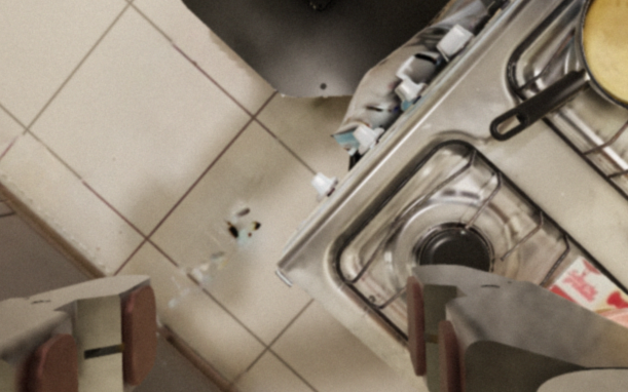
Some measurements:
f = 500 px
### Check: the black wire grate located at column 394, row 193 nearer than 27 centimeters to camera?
No

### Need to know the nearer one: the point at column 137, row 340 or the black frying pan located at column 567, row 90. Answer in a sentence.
The closer one is the point at column 137, row 340.

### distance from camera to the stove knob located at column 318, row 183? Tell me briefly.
Approximately 52.6 centimeters.

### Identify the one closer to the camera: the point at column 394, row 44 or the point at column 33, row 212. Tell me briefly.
The point at column 394, row 44, I think.

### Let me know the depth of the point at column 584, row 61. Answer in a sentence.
I'd say 40.5 centimeters.

